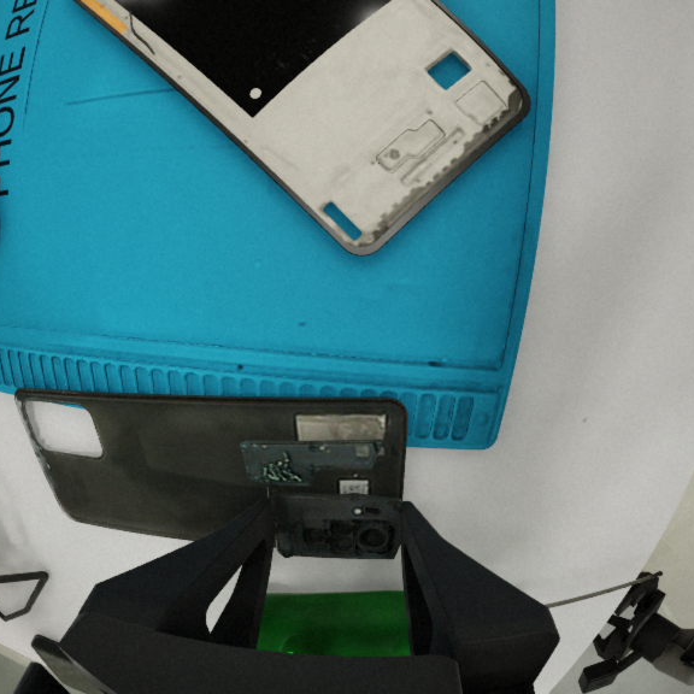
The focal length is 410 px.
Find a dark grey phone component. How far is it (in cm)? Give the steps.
Location: (293, 457)
Endpoints: (244, 463), (374, 462)
Apparent size = √((374 − 244)² + (463 − 462)²) = 130 px
True size ≈ 4.4 cm
Depth = focal length × true size / apparent size = 410 × 4.4 / 130 = 13.9 cm
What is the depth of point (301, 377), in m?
0.13
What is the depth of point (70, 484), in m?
0.14
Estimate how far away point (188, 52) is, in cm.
8.9
